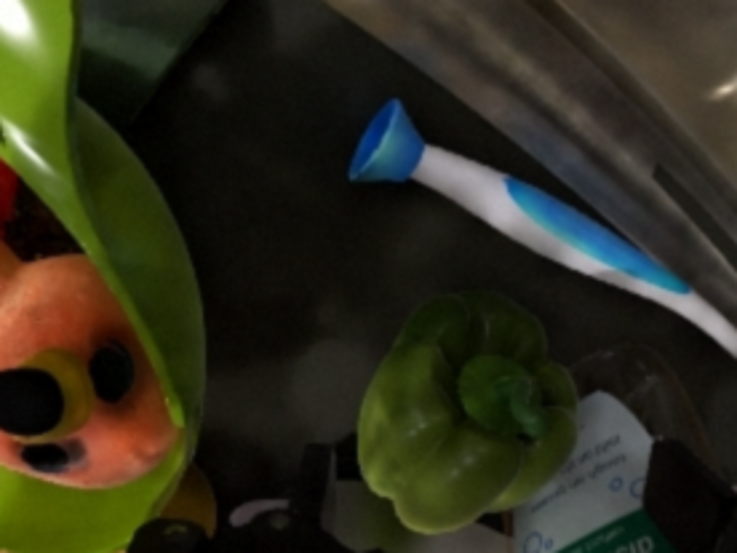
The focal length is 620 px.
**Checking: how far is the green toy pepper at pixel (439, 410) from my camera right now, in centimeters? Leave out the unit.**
18.5

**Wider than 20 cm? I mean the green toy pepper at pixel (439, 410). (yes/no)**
No

